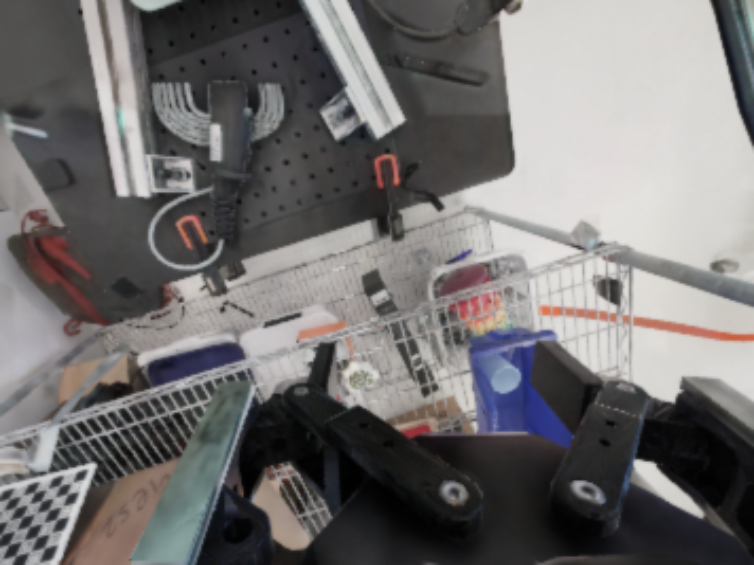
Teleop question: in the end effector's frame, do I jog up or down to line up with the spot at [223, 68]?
up
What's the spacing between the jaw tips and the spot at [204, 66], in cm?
44.3 cm
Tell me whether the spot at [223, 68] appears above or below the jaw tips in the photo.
above
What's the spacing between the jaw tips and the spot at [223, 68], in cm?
43.4 cm
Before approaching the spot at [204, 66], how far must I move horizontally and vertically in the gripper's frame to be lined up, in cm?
left: 21.8 cm, up: 20.1 cm
